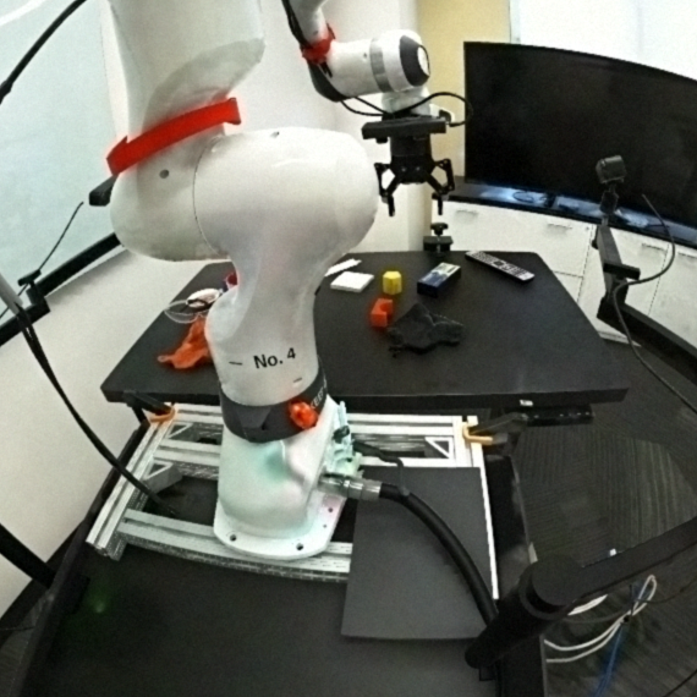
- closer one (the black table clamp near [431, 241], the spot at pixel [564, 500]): black table clamp near [431, 241]
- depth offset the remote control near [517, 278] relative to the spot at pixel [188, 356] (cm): 13.8
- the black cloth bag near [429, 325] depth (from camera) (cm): 70.4
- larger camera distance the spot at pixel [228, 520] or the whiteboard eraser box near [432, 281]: whiteboard eraser box near [432, 281]
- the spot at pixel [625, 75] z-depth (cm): 126.8
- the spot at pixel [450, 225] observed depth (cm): 213.0
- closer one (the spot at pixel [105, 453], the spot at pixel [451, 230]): spot at pixel [105, 453]
